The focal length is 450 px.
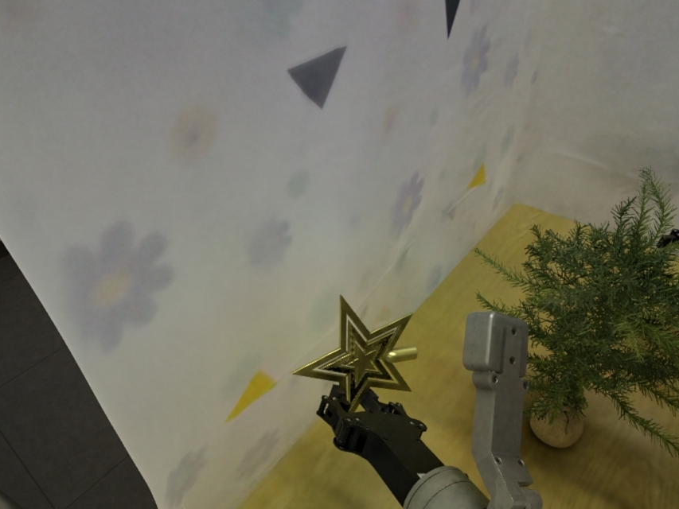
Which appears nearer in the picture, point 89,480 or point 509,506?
point 509,506

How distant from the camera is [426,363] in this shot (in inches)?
29.66

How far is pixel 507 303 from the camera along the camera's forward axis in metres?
0.850

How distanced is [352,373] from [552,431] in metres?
0.352

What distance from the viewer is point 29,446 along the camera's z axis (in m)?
1.467

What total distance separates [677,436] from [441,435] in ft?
1.127

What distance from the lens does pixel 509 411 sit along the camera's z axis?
11.58 inches

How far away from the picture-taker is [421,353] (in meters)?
0.770

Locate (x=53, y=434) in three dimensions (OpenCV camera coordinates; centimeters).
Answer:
(-93.3, 59.2, 149.4)

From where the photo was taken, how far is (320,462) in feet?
2.083

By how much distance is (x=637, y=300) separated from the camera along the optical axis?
432mm

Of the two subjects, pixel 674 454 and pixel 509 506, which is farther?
pixel 674 454

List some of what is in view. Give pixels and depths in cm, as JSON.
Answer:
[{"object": "gold star ornament", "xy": [351, 357], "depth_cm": 44.7}]

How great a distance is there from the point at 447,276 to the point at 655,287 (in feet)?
1.623

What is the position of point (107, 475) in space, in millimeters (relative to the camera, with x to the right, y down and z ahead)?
(-704, 673, 1382)

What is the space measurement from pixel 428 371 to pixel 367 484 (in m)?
0.210

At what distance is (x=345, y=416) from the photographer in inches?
15.05

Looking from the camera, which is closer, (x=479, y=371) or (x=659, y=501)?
(x=479, y=371)
